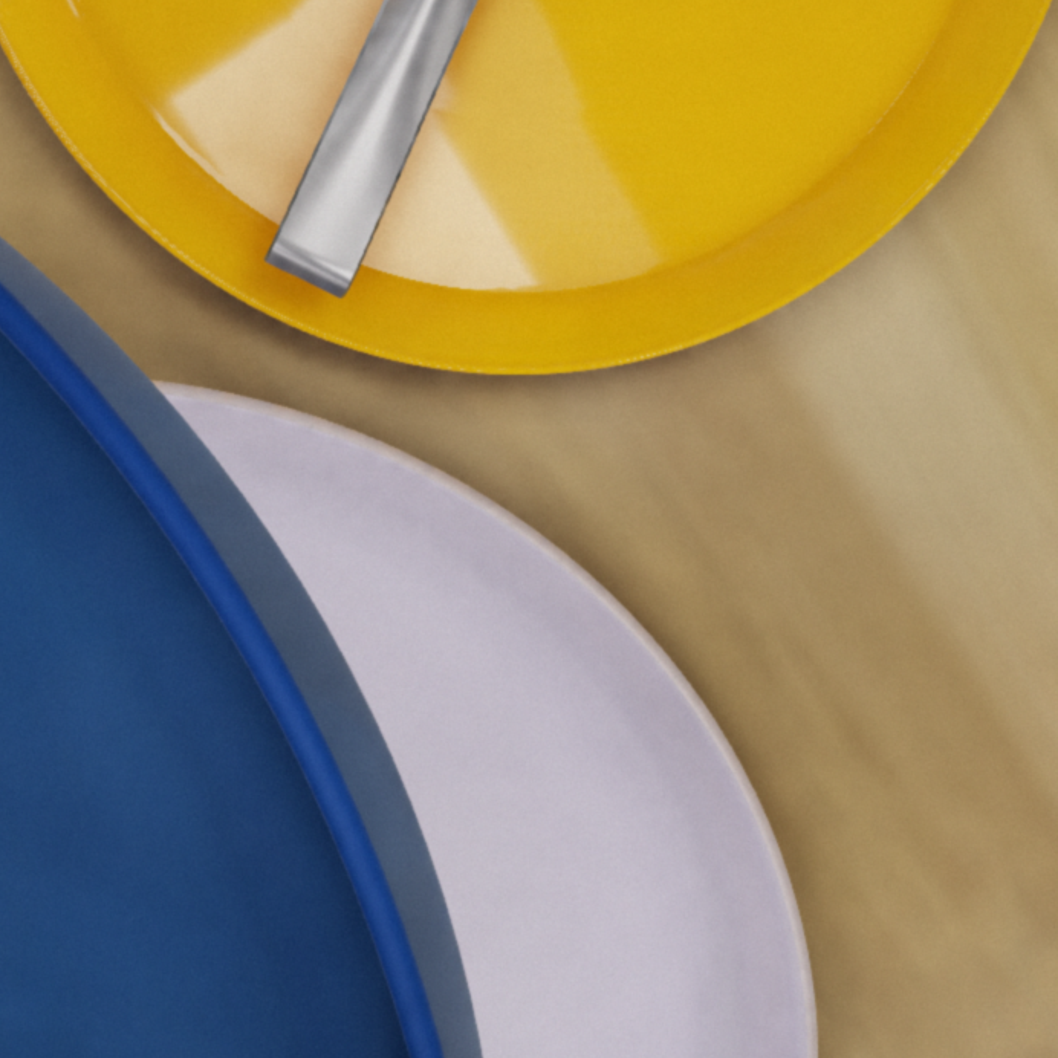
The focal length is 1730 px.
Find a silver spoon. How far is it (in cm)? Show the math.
Location: (370, 142)
Edge pixels: (373, 23), (450, 59)
Apparent span = sqrt((450 - 373)^2 + (59 - 23)^2) = 85 px
Physical span ≈ 1.3 cm
Depth = focal length * physical span / apparent span = 1730 * 1.3 / 85 = 26.5 cm
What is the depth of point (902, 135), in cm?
28.0
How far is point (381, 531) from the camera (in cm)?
29.4
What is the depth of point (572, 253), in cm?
28.5
